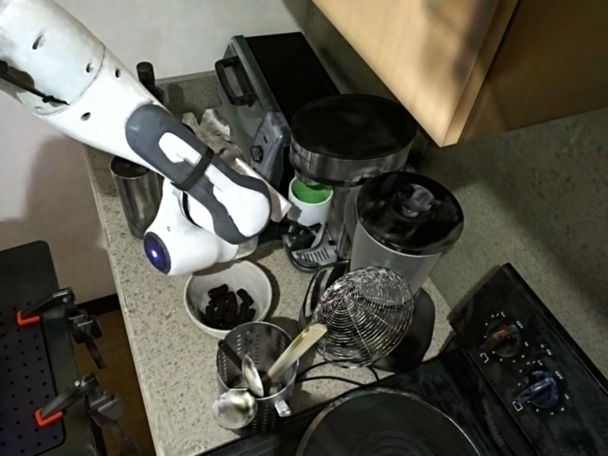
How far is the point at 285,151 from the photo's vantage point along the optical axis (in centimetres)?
100.2

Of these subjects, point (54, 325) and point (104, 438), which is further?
point (104, 438)

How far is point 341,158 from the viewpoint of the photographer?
2.607 feet

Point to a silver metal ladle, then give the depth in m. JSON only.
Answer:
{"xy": [243, 412], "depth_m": 0.657}

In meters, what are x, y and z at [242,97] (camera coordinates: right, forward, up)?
(-0.131, 1.051, 0.278)

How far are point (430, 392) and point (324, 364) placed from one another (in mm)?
190

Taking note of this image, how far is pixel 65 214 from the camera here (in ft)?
4.700

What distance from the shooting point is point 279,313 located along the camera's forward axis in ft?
3.145

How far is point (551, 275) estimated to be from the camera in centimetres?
73.1

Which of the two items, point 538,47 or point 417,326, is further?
point 417,326

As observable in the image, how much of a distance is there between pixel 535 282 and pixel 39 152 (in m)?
1.168

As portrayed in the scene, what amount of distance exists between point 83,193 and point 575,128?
4.079 feet

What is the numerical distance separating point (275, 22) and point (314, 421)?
953 mm

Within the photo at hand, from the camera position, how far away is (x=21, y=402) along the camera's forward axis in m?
0.858

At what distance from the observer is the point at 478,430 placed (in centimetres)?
79.3

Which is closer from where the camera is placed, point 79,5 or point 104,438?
point 79,5

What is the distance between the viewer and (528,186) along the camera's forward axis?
28.67 inches

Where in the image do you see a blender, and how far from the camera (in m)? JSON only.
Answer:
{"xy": [411, 200], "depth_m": 0.693}

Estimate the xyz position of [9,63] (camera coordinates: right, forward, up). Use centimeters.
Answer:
(-28.2, 47.3, 15.8)

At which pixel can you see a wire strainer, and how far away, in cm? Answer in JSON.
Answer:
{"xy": [322, 356], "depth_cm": 65.7}
